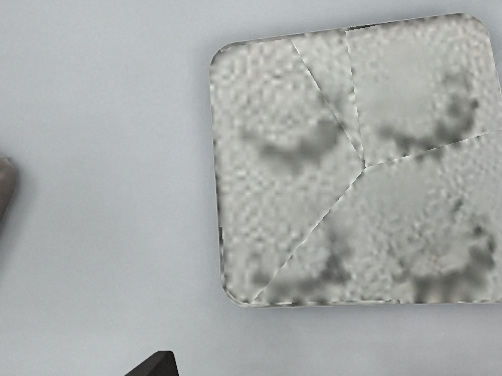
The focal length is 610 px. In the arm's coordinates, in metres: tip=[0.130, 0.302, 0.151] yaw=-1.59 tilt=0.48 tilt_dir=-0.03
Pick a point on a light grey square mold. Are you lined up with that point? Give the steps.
Light grey square mold: pixel (392, 208)
Going straight down, the gripper lands at: (403, 301)
Offset right in the picture ≈ -0.001 m
Offset up in the picture ≈ 0.025 m
Picture right, in the arm's axes = (cos(yaw), sin(yaw)) = (cos(-1.59), sin(-1.59)) = (-0.019, -1.000)
Picture up, in the arm's axes = (-sin(yaw), cos(yaw)) = (1.000, -0.019)
Move = offset right × picture right + offset up × picture up = -0.001 × (-0.019, -1.000) + 0.025 × (1.000, -0.019) = (0.025, 0.001) m
Target = tip + move = (0.130, 0.302) + (0.025, 0.001) = (0.155, 0.303) m
Length of the move = √(0.025² + 0.001²) = 0.025 m
Lined up (within 0.02 m)? 0.025 ≥ 0.02, so no
